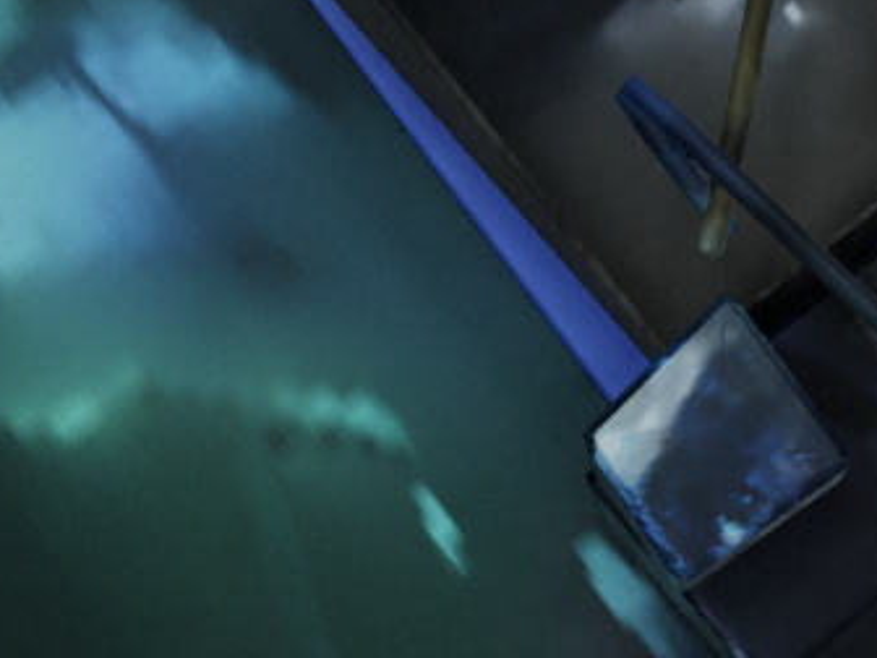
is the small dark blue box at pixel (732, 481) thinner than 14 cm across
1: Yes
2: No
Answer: 1
